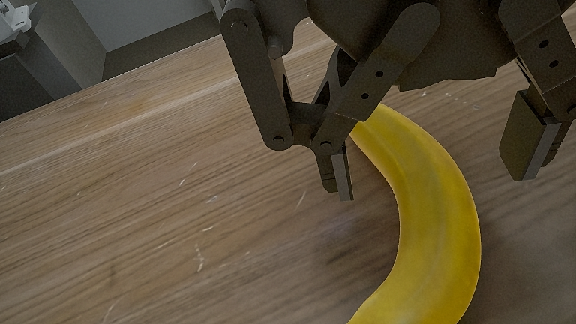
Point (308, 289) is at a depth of 7 inches.
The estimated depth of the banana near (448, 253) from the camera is 6 inches.
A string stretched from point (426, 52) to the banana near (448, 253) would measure 3 inches.
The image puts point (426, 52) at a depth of 4 inches.
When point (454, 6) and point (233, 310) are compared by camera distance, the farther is point (233, 310).
